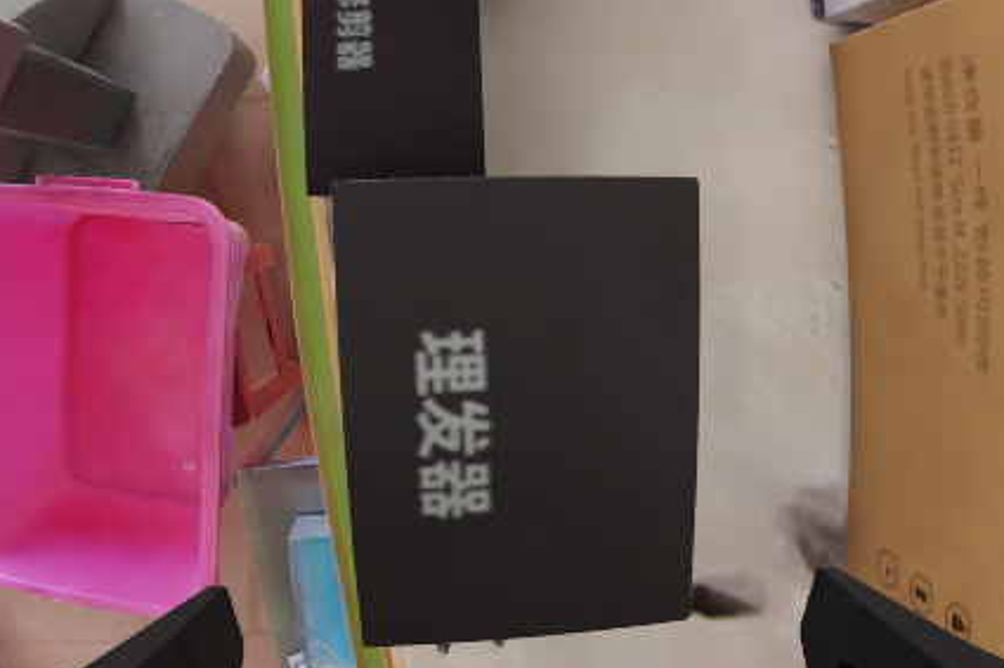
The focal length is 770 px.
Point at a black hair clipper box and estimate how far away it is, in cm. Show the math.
Position in the image: (483, 291)
Endpoints: (514, 177), (529, 637)
Size in pixels = √((529 - 514)² + (637 - 177)²) = 460 px
Real size ≈ 8.1 cm
Distance = focal length × real size / size in pixels = 770 × 8.1 / 460 = 13.6 cm
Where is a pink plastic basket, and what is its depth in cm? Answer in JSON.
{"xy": [81, 459], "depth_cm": 115.7}
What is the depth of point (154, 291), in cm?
112.3
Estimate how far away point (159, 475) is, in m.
1.175
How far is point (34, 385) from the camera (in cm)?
103.0
